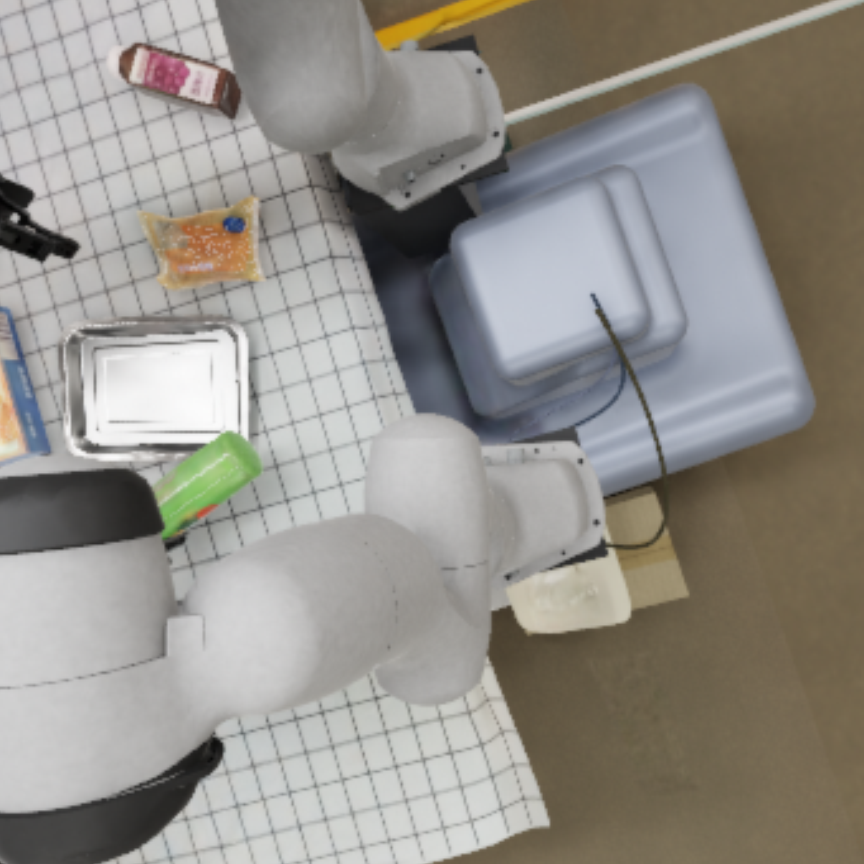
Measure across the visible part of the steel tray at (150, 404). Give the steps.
Actual size: about 25.5 cm
Edges: (61, 387), (248, 387)
Size in pixels = 248 - 61 = 187 px
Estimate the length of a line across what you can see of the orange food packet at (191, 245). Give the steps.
Actual size: about 14.2 cm
Edges: (152, 250), (258, 238)
Size in pixels = sqrt((258 - 152)^2 + (250 - 238)^2) = 107 px
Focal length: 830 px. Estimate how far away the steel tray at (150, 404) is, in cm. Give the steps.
Depth = focal length * actual size / size in pixels = 830 * 25.5 / 187 = 113.2 cm
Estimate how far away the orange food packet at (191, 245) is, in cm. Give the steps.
Depth = focal length * actual size / size in pixels = 830 * 14.2 / 107 = 110.1 cm
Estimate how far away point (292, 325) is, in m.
1.08
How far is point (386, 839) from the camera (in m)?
1.11
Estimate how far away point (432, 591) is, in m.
0.59
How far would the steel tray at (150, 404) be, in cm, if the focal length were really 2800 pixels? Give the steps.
Depth = focal length * actual size / size in pixels = 2800 * 25.5 / 187 = 381.8 cm
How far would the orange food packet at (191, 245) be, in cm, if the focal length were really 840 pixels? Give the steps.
Depth = focal length * actual size / size in pixels = 840 * 14.2 / 107 = 111.5 cm
